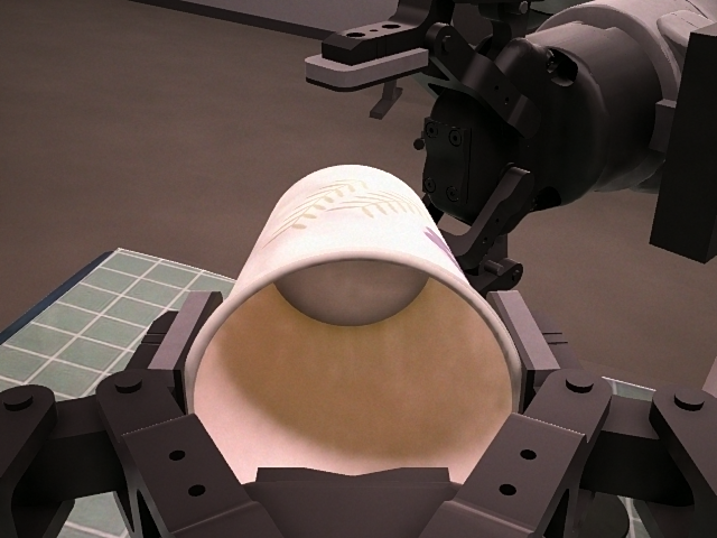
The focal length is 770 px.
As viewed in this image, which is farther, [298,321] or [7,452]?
[298,321]

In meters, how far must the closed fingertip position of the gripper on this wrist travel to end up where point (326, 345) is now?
0.043

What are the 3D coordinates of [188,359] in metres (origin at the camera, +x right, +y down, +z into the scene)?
(-0.033, 0.018, 0.151)

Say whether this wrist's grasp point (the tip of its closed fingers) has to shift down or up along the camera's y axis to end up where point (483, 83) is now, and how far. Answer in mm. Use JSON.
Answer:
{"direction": "up", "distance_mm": 79}

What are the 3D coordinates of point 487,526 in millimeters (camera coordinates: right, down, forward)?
(17, 34, 101)

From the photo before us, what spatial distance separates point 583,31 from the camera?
0.325m

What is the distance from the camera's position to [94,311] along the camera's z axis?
706 millimetres

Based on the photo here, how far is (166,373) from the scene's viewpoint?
0.494 feet

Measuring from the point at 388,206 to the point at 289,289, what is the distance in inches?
2.43

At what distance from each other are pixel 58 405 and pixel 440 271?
0.077 meters

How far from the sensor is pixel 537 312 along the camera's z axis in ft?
0.590

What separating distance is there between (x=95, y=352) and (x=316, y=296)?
470 mm

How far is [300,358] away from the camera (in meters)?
0.219

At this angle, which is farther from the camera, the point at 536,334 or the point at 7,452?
the point at 536,334

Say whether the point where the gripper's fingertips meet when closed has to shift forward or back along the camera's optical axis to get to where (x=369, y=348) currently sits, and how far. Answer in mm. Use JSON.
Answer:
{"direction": "forward", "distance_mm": 41}

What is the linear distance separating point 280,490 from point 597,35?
0.268 m

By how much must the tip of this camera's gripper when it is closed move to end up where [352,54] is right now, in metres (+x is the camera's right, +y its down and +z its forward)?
(-0.001, -0.080, 0.050)

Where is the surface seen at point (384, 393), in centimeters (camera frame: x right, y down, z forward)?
(0.7, 3.4, 21.0)

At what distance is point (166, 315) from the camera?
0.178 metres

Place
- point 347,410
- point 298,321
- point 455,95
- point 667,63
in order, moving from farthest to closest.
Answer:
1. point 667,63
2. point 455,95
3. point 298,321
4. point 347,410

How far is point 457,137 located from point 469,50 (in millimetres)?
34

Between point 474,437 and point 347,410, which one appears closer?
point 474,437

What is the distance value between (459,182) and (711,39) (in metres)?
0.105

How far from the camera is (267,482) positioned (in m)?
0.121

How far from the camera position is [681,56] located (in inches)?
12.76

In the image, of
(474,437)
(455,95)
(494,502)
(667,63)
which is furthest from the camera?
(667,63)

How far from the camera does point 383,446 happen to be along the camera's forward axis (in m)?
0.194
